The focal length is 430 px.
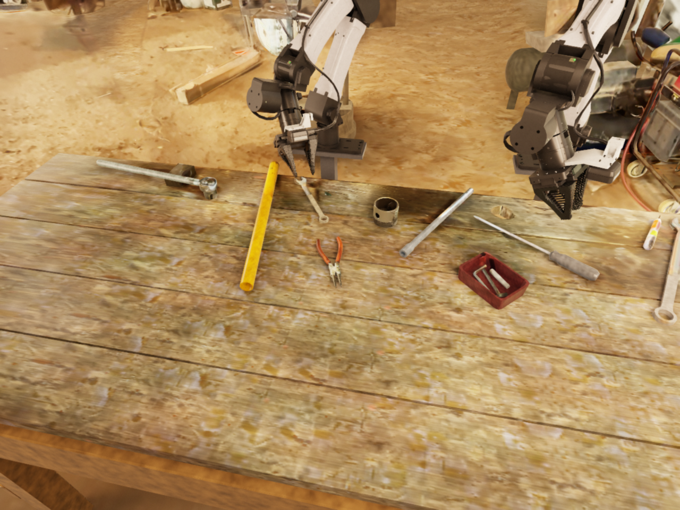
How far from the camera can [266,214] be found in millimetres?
974

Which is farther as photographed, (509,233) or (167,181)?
(167,181)

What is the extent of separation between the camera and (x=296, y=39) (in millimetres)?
1007

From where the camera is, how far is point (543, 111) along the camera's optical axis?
66.1 cm

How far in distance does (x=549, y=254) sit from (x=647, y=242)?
8.43 inches

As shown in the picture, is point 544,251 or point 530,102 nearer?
point 530,102

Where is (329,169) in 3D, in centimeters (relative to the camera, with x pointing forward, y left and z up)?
(127.1, 3.0, 25.2)

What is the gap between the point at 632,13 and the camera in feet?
2.624

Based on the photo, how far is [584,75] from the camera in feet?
2.212

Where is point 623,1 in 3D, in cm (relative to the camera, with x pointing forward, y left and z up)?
(74.8, -49.0, 43.8)

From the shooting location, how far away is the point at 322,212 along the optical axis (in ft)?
3.290

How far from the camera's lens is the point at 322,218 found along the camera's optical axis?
39.10 inches

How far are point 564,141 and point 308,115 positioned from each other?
519mm

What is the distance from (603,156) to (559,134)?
7.8 cm

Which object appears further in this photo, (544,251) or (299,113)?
(299,113)

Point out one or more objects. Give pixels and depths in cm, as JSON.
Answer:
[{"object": "metal piston", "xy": [389, 207], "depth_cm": 98.0}, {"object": "long yellow bar", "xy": [268, 195], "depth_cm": 102.2}, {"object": "silver ratchet", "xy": [204, 184], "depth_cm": 103.0}, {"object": "thin steel screwdriver", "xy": [560, 257], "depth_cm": 85.9}, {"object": "long steel bar", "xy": [410, 246], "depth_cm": 89.3}]

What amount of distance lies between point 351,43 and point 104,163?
0.704 metres

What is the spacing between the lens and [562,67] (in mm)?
678
